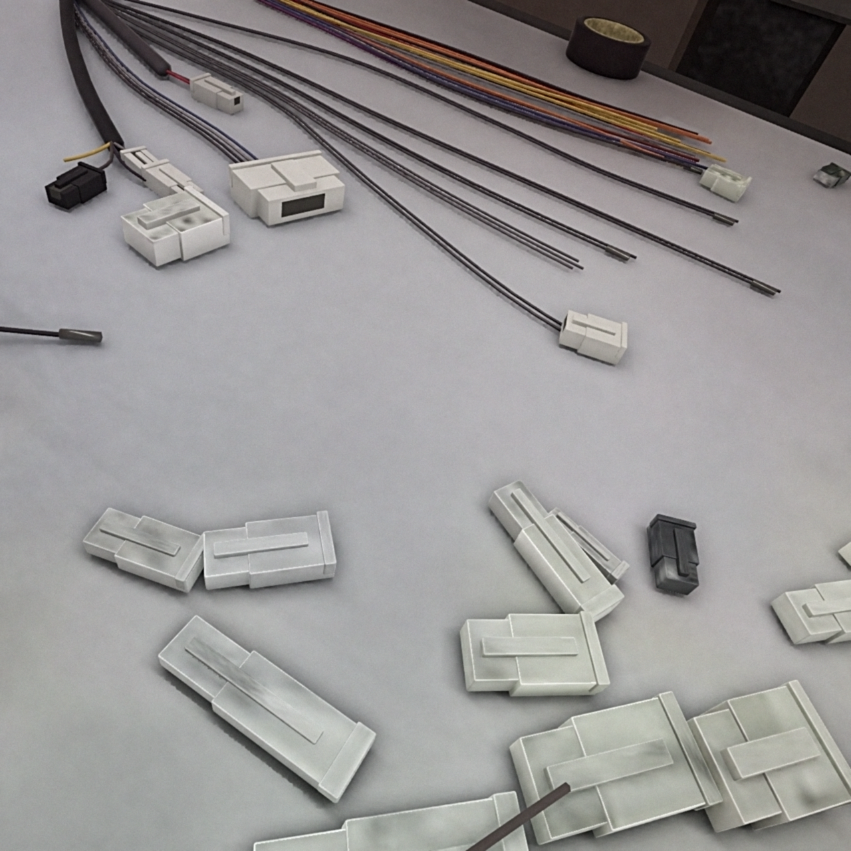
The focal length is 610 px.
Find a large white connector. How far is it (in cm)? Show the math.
Position in the image: (260, 184)
Edges: (232, 197), (339, 180)
Apparent size = √((339 - 232)² + (197 - 180)²) = 108 px
True size ≈ 3.6 cm
Depth = focal length · true size / apparent size = 610 · 3.6 / 108 = 20.3 cm
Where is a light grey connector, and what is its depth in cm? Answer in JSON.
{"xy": [160, 555], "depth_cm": 11.5}
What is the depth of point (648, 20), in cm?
185.7
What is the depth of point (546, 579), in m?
0.13
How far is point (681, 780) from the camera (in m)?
0.10
